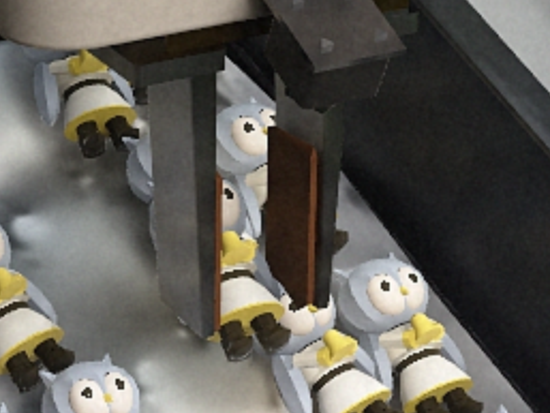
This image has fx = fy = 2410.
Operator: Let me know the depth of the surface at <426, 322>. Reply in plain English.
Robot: The camera's distance to the surface at <426, 322> comes out to 74.2cm.
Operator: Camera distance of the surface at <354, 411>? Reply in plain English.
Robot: The estimated depth of the surface at <354, 411> from the camera is 73.0cm.
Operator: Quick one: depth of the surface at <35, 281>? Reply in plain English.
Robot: In this image, the depth of the surface at <35, 281> is roughly 74.9cm.
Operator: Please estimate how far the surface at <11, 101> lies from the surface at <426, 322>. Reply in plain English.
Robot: The direct distance between the surface at <11, 101> and the surface at <426, 322> works out to 15.8cm.
